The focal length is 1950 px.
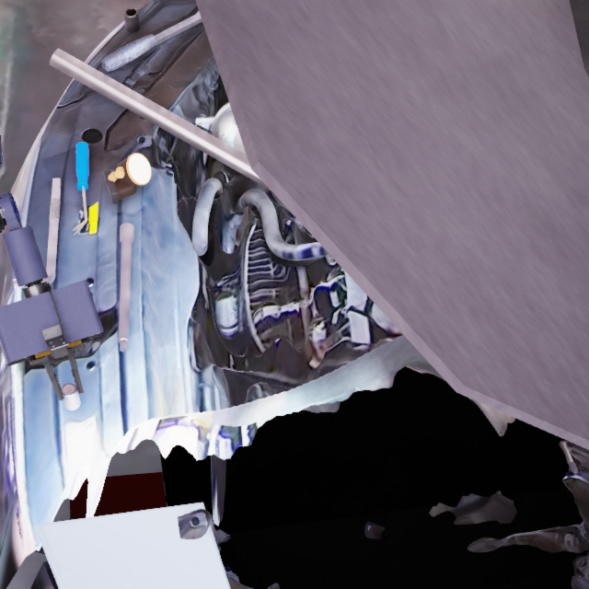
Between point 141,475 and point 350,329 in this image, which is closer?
point 350,329

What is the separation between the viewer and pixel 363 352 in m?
3.059

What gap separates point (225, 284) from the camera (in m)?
3.264

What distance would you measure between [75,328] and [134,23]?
0.784 m

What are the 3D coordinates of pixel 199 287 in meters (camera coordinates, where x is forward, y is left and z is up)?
(3.118, 0.153, 0.011)

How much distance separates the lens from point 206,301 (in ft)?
10.173

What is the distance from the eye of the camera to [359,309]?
122.90 inches

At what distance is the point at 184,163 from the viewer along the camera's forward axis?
11.233ft

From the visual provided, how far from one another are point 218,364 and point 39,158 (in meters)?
0.530

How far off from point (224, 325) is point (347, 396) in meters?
0.355

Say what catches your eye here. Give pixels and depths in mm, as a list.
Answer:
- thick engine hose [294, 255]: 3212 mm
- long silver pipe [182, 130]: 3328 mm
- silver socket [71, 401]: 2920 mm
- arched engine hose [202, 201]: 3302 mm
- silver extension bar [125, 257]: 3107 mm

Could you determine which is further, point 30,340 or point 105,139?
point 105,139

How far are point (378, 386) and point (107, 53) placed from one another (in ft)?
2.951

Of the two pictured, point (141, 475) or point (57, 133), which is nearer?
point (57, 133)

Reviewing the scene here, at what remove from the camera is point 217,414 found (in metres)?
2.858

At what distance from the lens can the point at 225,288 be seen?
10.700 feet

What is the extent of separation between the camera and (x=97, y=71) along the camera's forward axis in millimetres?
3357

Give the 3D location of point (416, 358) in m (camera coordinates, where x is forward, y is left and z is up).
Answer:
(2.941, -0.184, -0.097)
